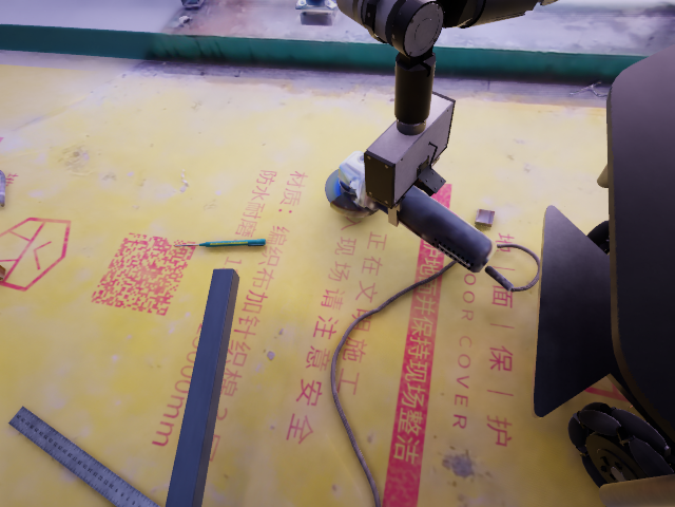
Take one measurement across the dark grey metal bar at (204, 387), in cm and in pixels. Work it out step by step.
True size ≈ 3.7 cm
Edge pixels: (189, 385), (220, 391)
Size in pixels = √((220 - 189)² + (391 - 385)²) = 32 px
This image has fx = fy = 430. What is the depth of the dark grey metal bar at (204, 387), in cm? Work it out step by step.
Distance from the camera = focal length · true size / size in pixels = 430 · 3.7 / 32 = 49.7 cm
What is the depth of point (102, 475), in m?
0.563
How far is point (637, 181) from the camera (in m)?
0.342
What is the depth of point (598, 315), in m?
0.479
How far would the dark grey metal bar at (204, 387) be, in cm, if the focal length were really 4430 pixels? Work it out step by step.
Distance from the camera = focal length · true size / size in pixels = 4430 · 3.7 / 32 = 512.2 cm
